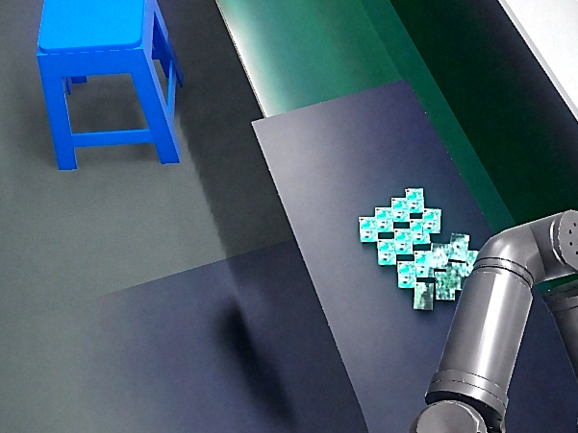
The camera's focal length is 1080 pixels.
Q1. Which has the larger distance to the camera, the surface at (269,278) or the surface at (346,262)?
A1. the surface at (269,278)

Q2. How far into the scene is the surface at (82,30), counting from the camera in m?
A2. 2.89 m

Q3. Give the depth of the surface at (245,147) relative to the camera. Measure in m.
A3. 3.21 m

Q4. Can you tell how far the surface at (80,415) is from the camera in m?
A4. 2.72 m

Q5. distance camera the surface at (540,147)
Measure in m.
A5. 2.19 m

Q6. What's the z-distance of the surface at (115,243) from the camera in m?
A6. 3.03 m

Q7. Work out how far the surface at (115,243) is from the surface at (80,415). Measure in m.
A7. 0.53 m

